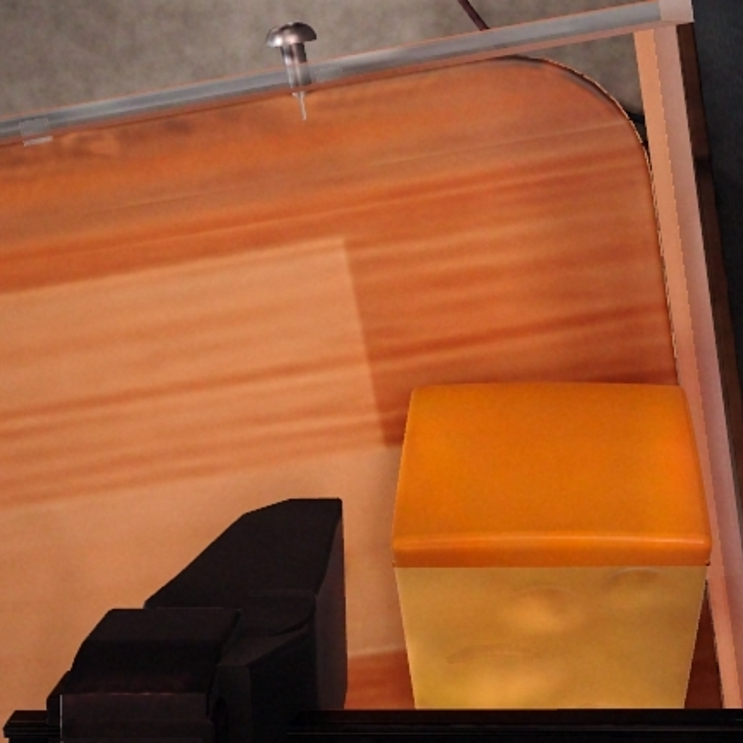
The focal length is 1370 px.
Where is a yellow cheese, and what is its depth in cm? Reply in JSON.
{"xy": [523, 580], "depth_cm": 16.7}
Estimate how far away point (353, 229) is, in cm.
18.6
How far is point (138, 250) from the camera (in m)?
0.19
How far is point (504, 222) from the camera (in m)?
0.19
